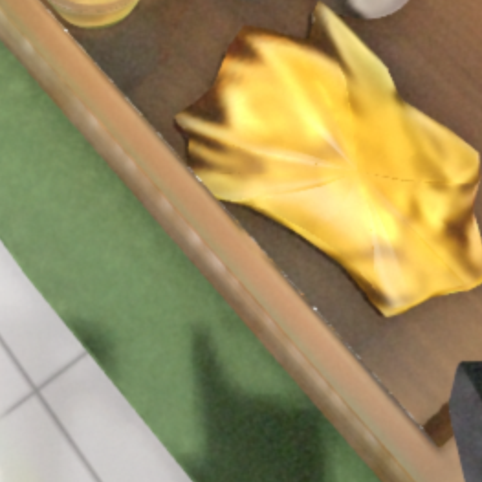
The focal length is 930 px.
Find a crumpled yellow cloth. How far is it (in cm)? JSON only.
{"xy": [365, 187], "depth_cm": 41.1}
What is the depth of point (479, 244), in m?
0.413
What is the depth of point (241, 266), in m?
0.383
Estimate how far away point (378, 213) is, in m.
0.407
